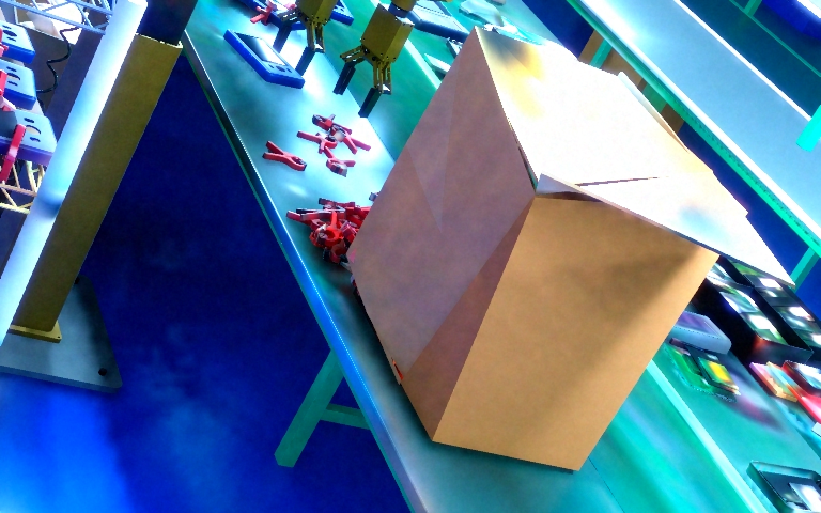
[request] Is the brown cardboard box at pixel (x=514, y=368) small enough across to fit a 0.8 m opening?
[A] Yes [B] No
[reply] [A] Yes
[request] closer to camera: the electronic component at pixel (x=703, y=366) or the brown cardboard box at pixel (x=514, y=368)?
[A] the electronic component [B] the brown cardboard box
[reply] [B] the brown cardboard box
[request] What's the distance from my viewpoint to the red clamp at pixel (x=297, y=166)?
[A] 3.01 m [B] 0.80 m [C] 1.25 m [D] 1.94 m
[reply] [A] 3.01 m
